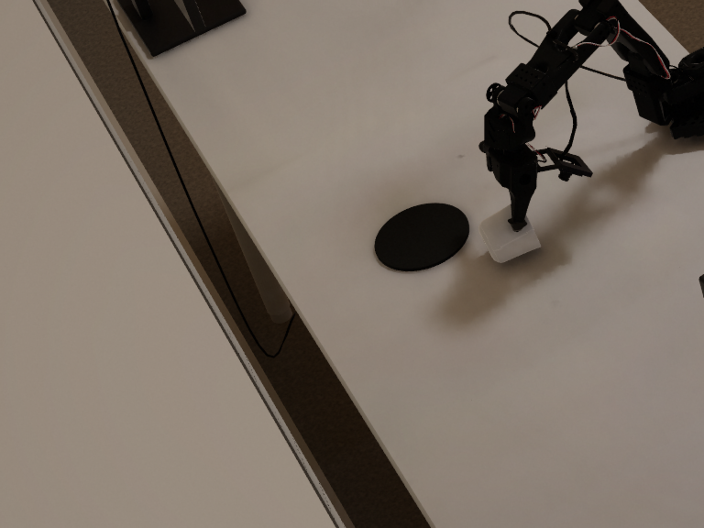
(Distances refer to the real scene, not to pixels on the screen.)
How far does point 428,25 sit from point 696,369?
832 millimetres

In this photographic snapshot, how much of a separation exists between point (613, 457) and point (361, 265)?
0.51 meters

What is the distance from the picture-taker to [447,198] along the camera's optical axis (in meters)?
3.32

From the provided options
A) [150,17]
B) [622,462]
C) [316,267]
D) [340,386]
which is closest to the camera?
[622,462]

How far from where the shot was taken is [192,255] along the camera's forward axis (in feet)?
14.60

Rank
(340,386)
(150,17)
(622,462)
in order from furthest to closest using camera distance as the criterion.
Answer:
(340,386)
(150,17)
(622,462)

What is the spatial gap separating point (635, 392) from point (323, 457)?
1225 millimetres

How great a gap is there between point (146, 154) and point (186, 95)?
122.3cm

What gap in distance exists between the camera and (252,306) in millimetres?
4448

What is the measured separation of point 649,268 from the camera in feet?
10.22

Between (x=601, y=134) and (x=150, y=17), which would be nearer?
(x=601, y=134)

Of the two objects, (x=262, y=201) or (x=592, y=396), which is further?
(x=262, y=201)

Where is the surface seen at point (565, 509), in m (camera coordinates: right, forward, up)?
(0.231, 2.863, -0.266)

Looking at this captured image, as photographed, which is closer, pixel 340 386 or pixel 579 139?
pixel 579 139

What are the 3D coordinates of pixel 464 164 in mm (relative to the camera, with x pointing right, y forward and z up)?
(143, 3359, 126)

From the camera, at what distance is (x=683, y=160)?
324.3 cm

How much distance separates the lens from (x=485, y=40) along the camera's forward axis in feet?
11.63

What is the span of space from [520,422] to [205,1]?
1.06 metres

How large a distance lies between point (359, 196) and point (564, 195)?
27.6cm

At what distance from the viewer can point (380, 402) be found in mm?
3072

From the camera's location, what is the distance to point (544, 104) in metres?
3.08

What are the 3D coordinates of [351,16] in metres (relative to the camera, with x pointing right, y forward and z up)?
(-0.001, 3.678, 0.345)

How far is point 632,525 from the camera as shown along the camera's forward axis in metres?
2.82
